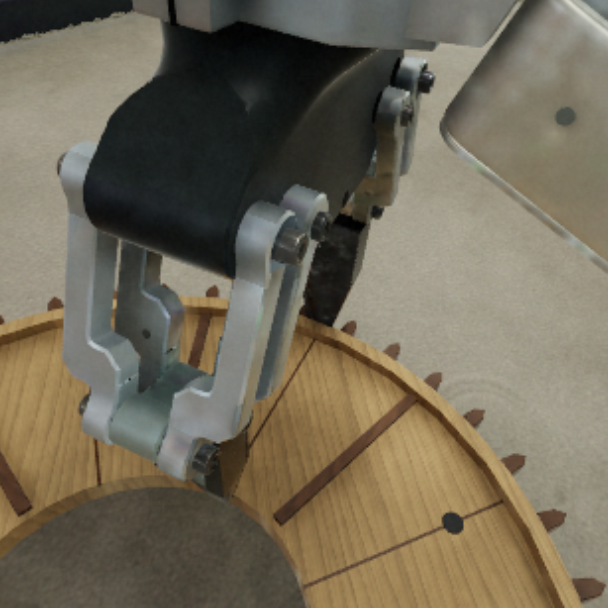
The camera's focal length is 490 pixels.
How far from the camera would you say the point at <113, 555> is? In inches, please.
Roughly 8.8 in
i need the depth for the point at <585, 569>
In inches, please.
Roughly 8.9 in
Checking: how far is the point at <173, 193> from the point at <531, 288>? In inches, please.
Roughly 14.1 in
What's the straight distance from the point at <113, 555> over to the point at <416, 313>? In inches, please.
Roughly 8.9 in
Report the depth value at the point at <416, 313>. In inches, please.
Roughly 13.4 in
